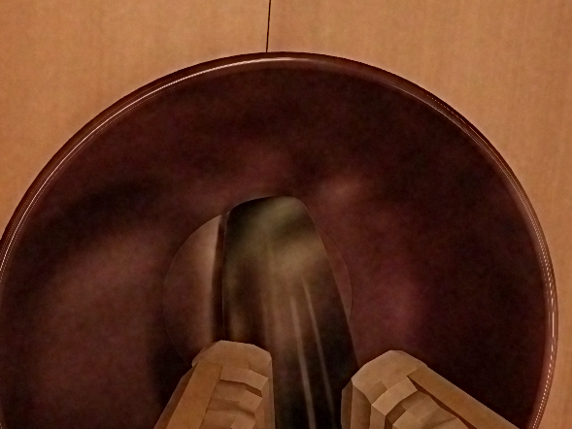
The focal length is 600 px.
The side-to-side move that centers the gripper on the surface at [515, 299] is fifty-seven millimetres right.
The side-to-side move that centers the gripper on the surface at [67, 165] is fifty-two millimetres left.
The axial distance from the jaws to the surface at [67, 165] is sixteen millimetres.
